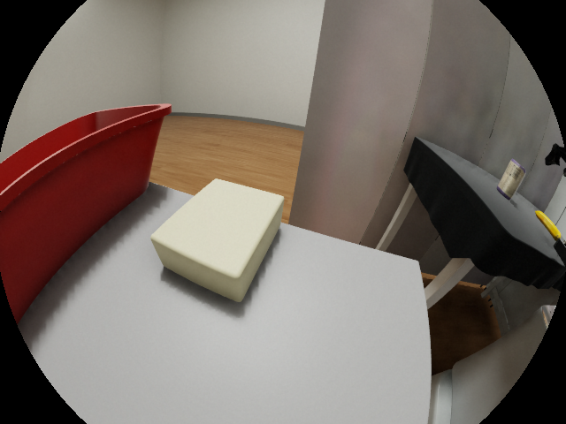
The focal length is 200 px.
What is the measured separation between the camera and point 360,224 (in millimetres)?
936

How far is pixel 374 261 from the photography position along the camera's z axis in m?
0.117

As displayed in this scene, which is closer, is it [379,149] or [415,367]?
[415,367]

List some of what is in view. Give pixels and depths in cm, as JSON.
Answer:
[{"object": "cream rectangular block", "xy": [240, 225], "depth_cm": 9.4}, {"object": "red container", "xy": [59, 184], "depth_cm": 5.8}]

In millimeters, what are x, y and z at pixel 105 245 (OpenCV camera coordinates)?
(-119, 22, 95)

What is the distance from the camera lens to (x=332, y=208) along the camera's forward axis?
0.931 m

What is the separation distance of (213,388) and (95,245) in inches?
4.67

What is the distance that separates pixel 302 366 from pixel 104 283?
0.112 metres

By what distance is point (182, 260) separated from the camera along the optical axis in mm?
79

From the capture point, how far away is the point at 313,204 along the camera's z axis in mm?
948

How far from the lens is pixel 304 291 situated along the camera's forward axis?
0.096 meters

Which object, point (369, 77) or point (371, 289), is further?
point (369, 77)

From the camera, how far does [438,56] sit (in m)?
0.409

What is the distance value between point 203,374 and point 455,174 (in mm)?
541

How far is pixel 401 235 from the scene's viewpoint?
2.940 feet

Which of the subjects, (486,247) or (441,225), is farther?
(441,225)

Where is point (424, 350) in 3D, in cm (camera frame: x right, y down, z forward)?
(7.4, 7.3, 6.8)

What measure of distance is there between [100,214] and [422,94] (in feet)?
2.927
